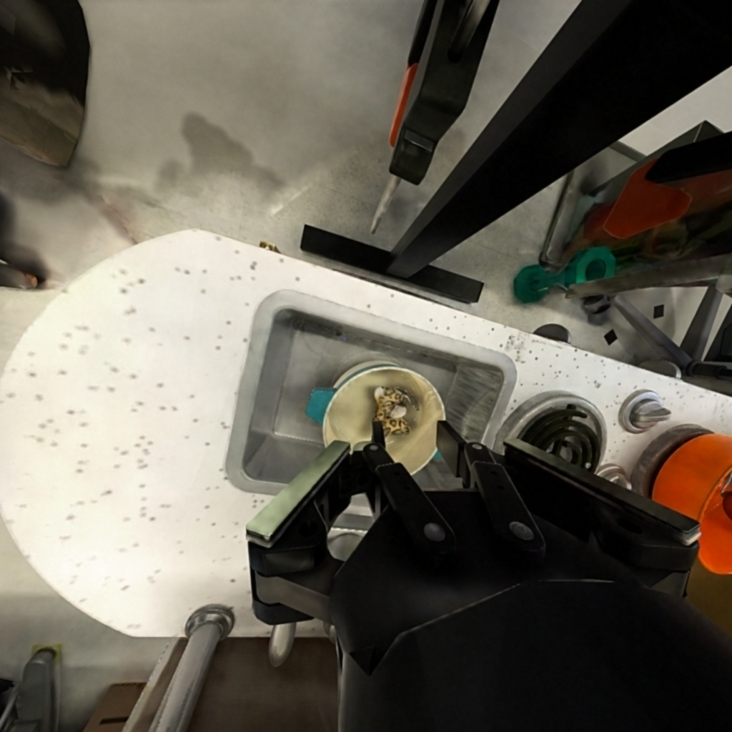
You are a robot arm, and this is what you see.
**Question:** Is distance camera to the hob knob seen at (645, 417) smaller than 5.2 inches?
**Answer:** No.

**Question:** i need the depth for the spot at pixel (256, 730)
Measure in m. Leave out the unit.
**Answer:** 0.189

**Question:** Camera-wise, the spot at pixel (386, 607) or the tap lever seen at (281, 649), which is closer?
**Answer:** spot at pixel (386, 607)

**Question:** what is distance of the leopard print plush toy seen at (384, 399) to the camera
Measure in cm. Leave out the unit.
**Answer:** 24.7

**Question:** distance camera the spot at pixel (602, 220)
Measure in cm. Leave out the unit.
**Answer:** 67.7

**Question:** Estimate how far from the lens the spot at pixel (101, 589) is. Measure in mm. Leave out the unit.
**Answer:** 203

